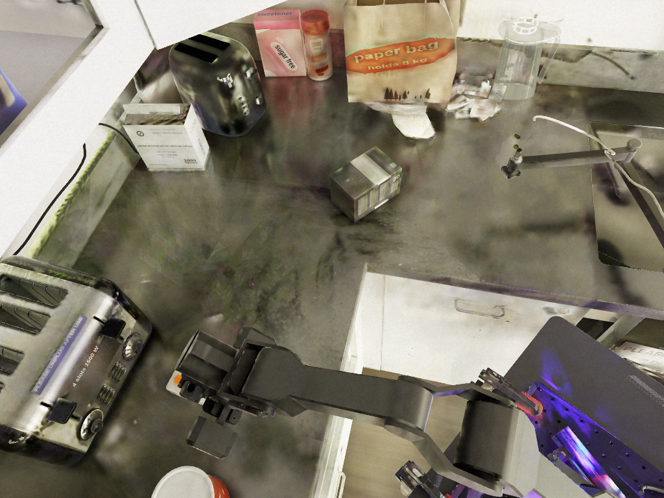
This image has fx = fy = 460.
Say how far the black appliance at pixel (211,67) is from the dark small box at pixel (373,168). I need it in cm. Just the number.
44
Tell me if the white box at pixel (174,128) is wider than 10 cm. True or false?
True
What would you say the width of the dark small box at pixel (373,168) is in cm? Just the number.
16
